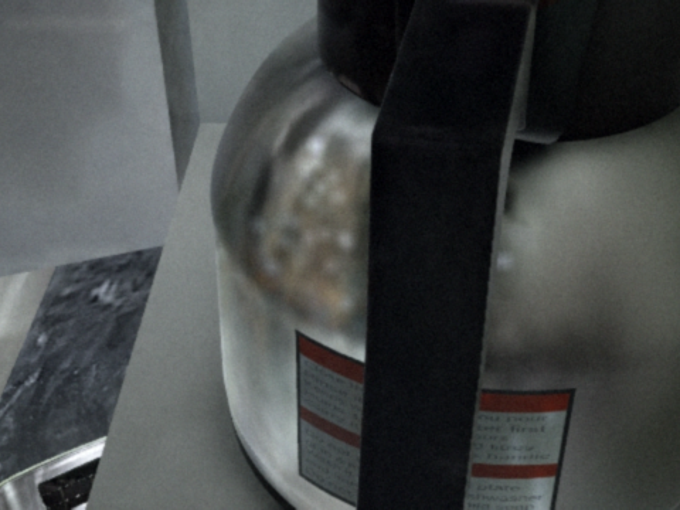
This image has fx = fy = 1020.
Query: Checking: how far is pixel 316,451 from my camera right now?
Result: 27 cm
Query: What depth would a depth sensor at the camera report for pixel 615,411?
Result: 24 cm
Query: Estimate how far from the lens pixel 61,313 is.
Result: 118 cm
Query: From where this photo was taken, how far away is pixel 363,462?
Result: 20 cm
Query: How far away does pixel 291,503 sit from the point where this was shot?
Result: 30 cm
Query: Now find how far pixel 61,313 is from pixel 615,411.
Result: 101 cm
Query: Please verify whether the lens is less than 9 cm from pixel 502,162. (Y/N)
Result: N
Query: Depth of pixel 323,371 from the viewer?
Result: 25 cm
